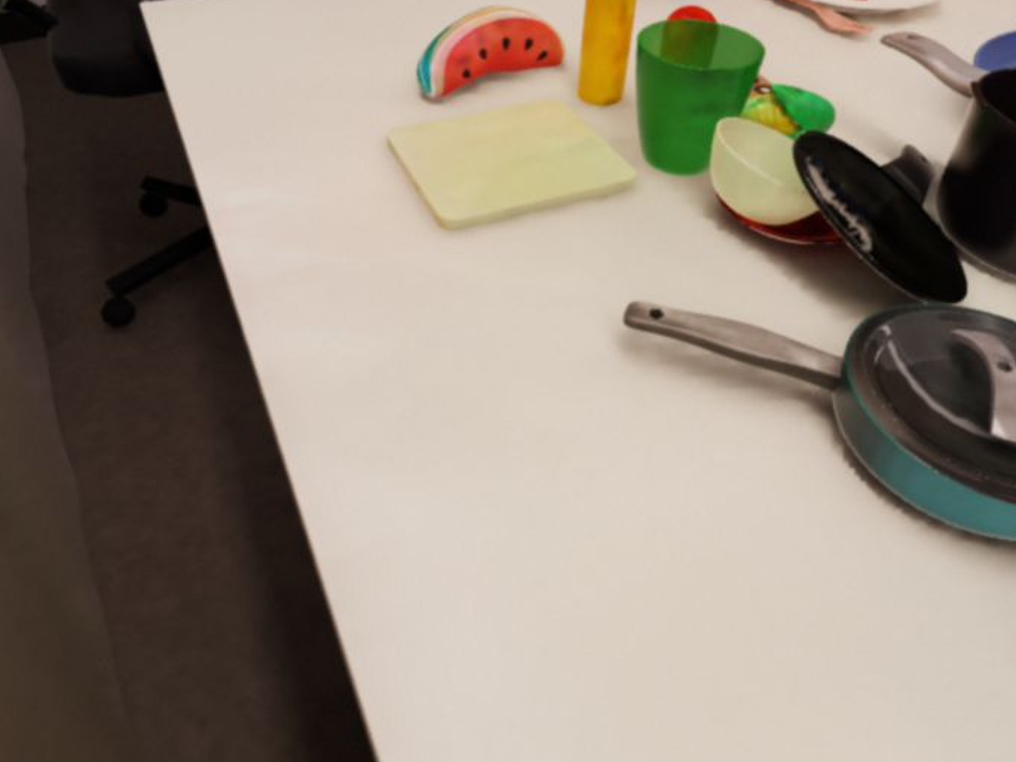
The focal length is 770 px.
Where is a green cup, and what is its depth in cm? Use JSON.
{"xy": [691, 95], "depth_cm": 45.4}
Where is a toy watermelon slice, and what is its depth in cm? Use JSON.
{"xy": [473, 54], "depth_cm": 57.5}
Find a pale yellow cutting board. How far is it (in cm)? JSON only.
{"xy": [538, 167], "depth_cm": 49.4}
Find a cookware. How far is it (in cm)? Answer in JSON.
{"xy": [961, 389], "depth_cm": 33.0}
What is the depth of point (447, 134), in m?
0.524
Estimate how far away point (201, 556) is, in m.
1.126
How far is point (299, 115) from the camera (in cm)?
56.0
